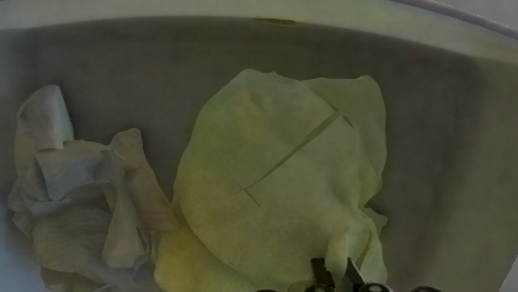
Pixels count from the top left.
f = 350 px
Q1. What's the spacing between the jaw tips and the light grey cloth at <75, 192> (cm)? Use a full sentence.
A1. The straight-line distance between the gripper tips and the light grey cloth at <75, 192> is 16.1 centimeters.

